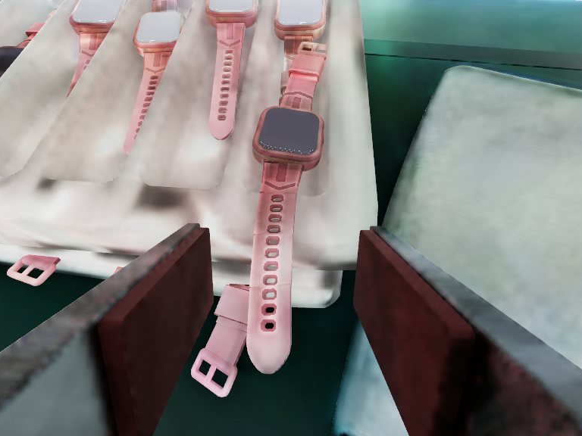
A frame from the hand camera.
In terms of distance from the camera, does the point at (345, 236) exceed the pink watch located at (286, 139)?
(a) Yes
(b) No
b
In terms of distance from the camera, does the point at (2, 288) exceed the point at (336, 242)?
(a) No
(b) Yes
b
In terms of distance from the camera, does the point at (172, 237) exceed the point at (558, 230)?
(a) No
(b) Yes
a
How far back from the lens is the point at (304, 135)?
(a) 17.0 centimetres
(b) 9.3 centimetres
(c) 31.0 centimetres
a
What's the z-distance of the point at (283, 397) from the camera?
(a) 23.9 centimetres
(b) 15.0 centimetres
b
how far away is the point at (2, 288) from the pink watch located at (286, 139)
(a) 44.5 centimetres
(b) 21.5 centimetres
b
